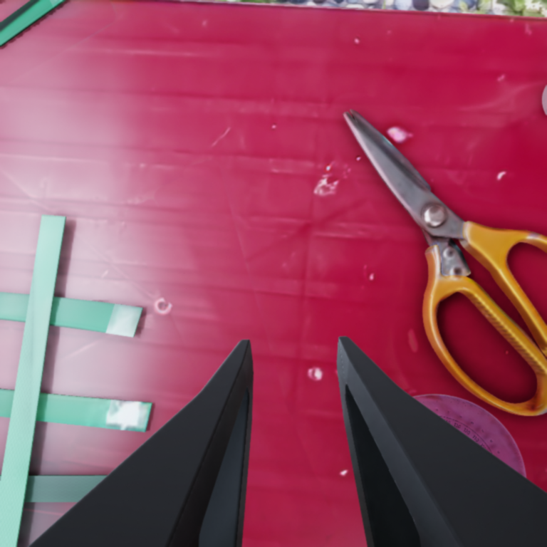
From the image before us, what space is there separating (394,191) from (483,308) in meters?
0.086

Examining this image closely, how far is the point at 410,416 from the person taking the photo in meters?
0.061

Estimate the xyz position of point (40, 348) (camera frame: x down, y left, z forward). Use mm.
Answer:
(47, 145, 201)

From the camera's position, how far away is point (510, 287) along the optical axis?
0.187 meters

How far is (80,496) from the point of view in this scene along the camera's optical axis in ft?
0.642

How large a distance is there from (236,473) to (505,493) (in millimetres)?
63

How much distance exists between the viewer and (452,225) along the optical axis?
19.4 cm

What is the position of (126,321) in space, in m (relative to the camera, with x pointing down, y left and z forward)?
(0.030, 0.092, 0.202)

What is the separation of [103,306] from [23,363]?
0.059m

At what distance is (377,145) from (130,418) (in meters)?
0.228

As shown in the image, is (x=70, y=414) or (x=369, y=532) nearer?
(x=369, y=532)

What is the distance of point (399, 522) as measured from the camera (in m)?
0.077

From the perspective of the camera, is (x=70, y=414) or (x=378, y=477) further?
(x=70, y=414)

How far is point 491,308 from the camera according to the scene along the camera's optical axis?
186mm

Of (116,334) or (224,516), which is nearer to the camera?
(224,516)

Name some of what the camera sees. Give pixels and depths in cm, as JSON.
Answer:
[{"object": "orange handled scissors", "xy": [443, 260], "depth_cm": 19.2}, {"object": "green strip", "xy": [128, 414], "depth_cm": 19.9}]

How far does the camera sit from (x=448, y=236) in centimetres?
19.4

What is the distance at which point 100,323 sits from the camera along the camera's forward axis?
0.203 metres
